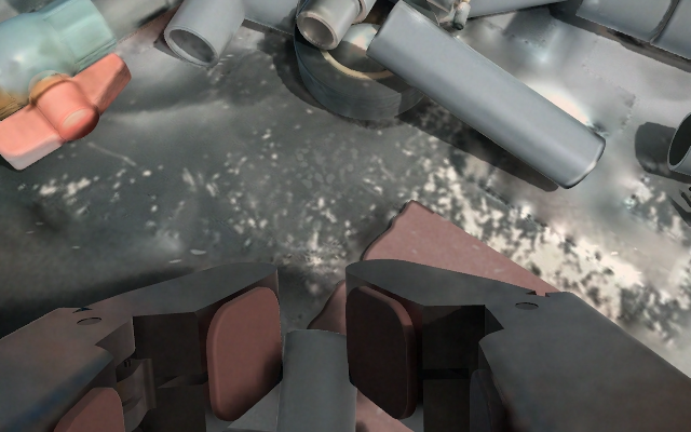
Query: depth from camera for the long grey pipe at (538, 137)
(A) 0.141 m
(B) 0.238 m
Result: B
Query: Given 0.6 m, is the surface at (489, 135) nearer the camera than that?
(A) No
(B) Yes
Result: B
